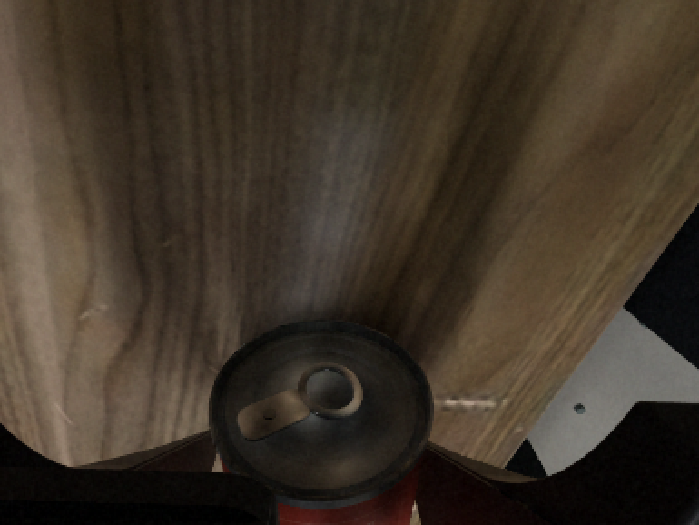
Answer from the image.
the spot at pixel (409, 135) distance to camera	11.3 centimetres
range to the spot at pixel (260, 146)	11.1 centimetres
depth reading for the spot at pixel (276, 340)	13.9 centimetres
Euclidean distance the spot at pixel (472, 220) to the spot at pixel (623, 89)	5.5 centimetres
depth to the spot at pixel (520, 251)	13.7 centimetres
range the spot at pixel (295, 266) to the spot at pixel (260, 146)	4.3 centimetres
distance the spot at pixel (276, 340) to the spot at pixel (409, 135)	8.5 centimetres
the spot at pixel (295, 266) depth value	13.2 centimetres
